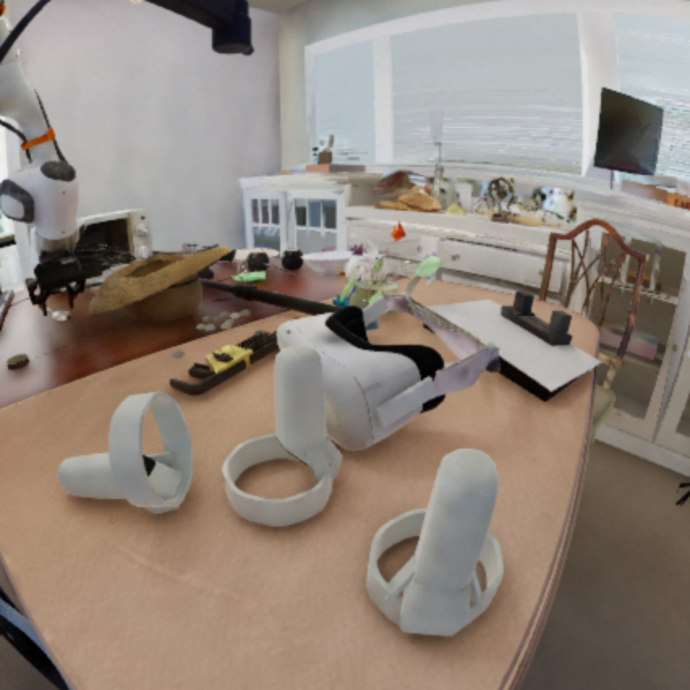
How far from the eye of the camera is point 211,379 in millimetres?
487

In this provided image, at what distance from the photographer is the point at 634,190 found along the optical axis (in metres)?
1.303

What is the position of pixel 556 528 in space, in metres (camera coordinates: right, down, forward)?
(0.177, 0.148, 0.285)

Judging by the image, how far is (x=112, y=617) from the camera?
198mm

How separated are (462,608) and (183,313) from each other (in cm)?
69.3

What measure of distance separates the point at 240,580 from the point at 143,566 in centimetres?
7.5

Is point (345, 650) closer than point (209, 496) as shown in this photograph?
Yes

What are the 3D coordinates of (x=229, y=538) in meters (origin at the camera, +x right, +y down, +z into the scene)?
(-0.086, 0.148, 0.280)

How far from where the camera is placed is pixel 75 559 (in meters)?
0.235

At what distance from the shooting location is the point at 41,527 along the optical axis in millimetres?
257

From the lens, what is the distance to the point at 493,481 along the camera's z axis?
17.0cm

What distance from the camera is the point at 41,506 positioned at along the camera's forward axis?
27.9cm

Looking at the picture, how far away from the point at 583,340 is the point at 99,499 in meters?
0.770

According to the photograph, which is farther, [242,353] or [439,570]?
[242,353]

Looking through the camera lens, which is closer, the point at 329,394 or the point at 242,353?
the point at 329,394

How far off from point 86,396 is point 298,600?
1.328ft

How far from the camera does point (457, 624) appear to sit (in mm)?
188
